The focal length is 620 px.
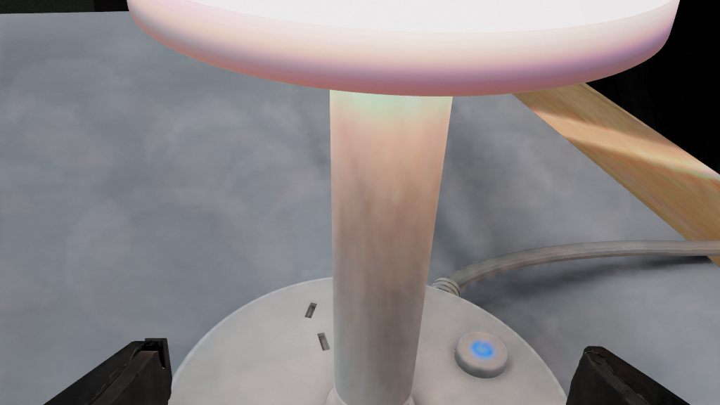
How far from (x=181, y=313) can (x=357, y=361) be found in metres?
0.115

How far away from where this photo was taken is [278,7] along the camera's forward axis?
0.224 feet

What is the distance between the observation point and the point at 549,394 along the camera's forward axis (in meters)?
0.176

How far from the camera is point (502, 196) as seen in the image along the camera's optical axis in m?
0.318

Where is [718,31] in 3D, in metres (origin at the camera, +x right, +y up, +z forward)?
(0.868, 0.412, 1.497)

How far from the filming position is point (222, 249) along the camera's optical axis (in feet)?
0.888

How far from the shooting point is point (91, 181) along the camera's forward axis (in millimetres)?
309

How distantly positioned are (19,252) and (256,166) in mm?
120

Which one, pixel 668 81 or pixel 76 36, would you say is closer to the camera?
pixel 76 36

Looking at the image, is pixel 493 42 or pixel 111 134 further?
pixel 111 134

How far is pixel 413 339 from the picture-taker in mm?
145

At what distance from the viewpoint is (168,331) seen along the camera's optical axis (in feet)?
0.752

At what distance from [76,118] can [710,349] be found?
1.123 ft

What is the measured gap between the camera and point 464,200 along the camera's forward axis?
314mm

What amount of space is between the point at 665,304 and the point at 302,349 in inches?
6.29

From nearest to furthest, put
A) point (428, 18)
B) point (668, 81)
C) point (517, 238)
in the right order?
point (428, 18) < point (517, 238) < point (668, 81)

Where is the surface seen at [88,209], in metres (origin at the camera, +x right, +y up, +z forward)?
(-0.127, -0.003, 0.289)
